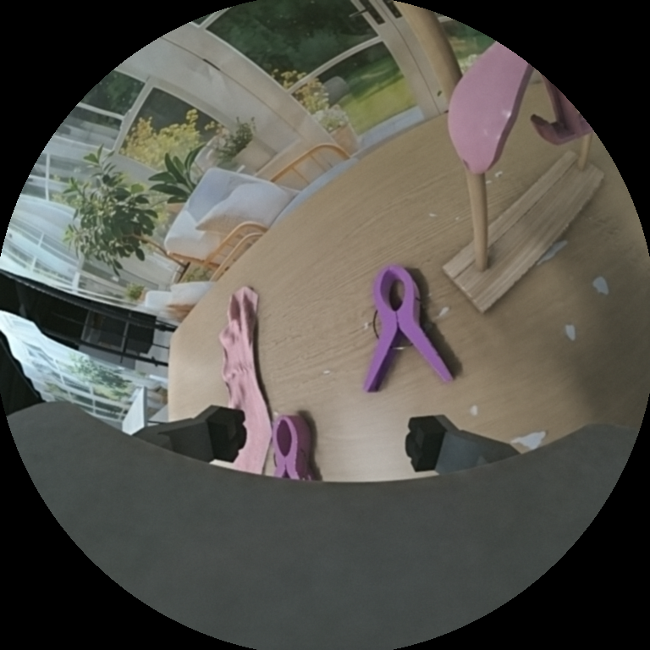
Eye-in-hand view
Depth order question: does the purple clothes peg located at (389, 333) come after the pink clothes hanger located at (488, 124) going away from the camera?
Yes
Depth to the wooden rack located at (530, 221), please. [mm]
Around 171 mm
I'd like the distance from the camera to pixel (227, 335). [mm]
Around 468 mm
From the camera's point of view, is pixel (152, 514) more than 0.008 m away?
Yes
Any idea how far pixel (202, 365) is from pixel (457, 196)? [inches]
Around 25.7 in
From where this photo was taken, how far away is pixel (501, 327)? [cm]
Around 19.0 cm
